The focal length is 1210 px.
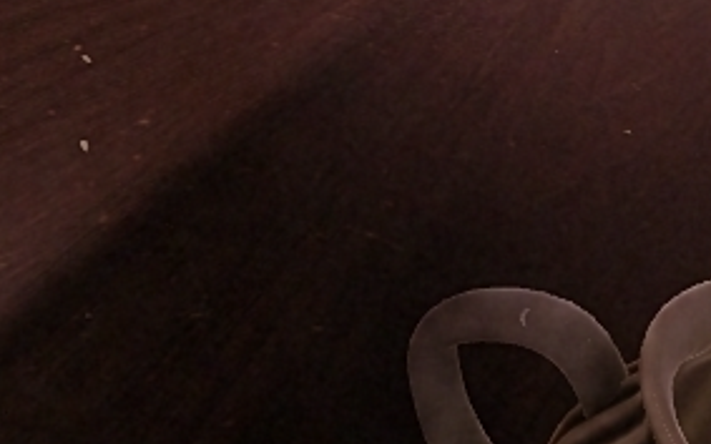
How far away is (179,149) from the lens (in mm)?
362

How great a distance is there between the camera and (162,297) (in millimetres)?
308

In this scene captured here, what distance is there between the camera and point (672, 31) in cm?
51.7

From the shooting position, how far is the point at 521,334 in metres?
0.22

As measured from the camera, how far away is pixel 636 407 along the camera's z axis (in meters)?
0.21

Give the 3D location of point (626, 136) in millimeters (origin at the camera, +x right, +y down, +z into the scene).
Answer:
(97, -31, 431)

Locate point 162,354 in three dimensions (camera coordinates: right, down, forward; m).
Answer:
(-0.046, 0.032, 0.292)

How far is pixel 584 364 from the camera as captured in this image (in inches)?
8.68

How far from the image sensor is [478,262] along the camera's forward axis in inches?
13.80

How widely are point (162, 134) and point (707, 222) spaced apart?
179 mm

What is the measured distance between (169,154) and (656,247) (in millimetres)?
153

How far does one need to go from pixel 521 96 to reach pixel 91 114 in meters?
0.16

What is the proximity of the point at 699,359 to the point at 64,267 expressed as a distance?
0.16 m

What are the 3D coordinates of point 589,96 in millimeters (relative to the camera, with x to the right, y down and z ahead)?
(88, -47, 450)

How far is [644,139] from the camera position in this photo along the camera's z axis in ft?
1.42

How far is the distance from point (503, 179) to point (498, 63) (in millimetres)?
80

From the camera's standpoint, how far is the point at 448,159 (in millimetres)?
392
